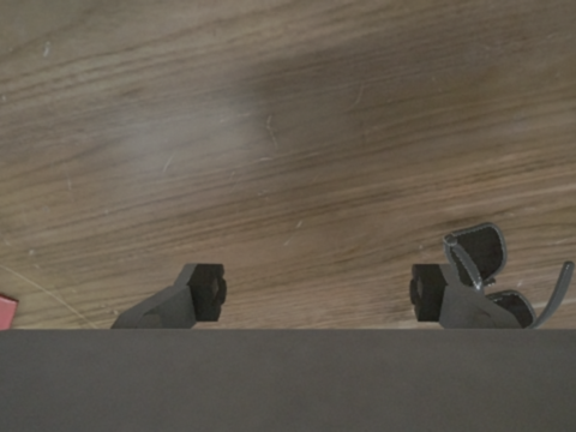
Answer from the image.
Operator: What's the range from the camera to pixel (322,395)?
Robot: 8.7 cm
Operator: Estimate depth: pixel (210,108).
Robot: 24.0 cm
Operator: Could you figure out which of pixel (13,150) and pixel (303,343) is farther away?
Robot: Pixel (13,150)
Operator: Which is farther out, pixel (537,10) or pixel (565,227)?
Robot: Pixel (565,227)
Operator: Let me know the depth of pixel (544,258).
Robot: 27.8 cm
